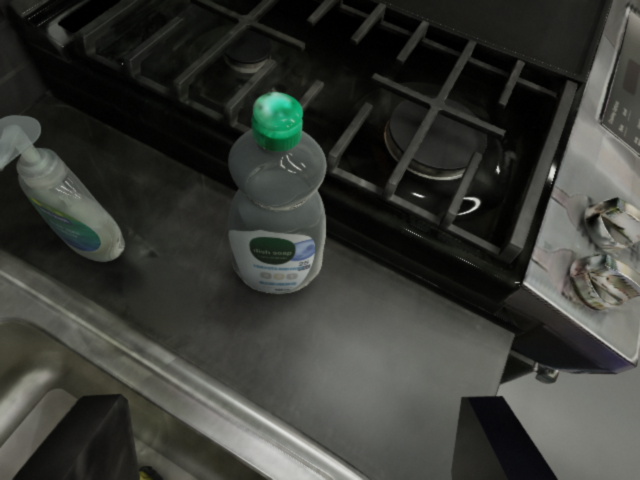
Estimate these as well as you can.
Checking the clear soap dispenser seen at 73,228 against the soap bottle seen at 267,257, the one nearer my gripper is the soap bottle.
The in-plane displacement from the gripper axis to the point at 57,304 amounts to 0.243 m left and 0.125 m down.
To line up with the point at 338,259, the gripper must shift right.
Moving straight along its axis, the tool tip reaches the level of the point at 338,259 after 0.367 m.
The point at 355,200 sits 0.406 m from the camera.
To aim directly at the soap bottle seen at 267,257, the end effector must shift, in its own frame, down.
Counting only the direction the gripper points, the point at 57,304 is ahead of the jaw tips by 0.301 m.
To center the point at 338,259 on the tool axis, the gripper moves 0.024 m right and 0.105 m down.
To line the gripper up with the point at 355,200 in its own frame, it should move 0.038 m right and 0.032 m down.
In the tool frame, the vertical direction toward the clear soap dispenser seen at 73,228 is down.
